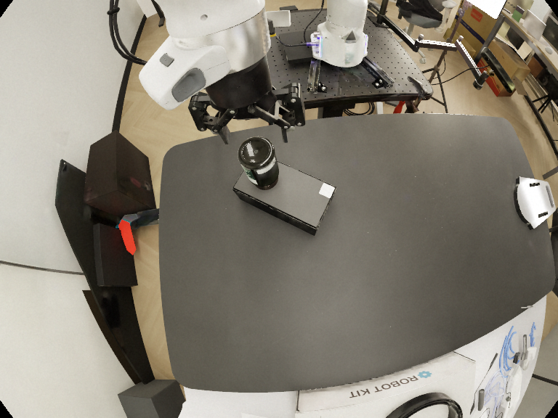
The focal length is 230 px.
What width must the gripper clear to close on the bottle near (254,154) (mm)?
62
Please compare the black ring near (413,404) and the slotted plate near (533,199) and say which is nearer to the camera.
black ring
Estimate the real-world distance between the black ring near (413,404) and the black box near (305,228). In mm, please.
458
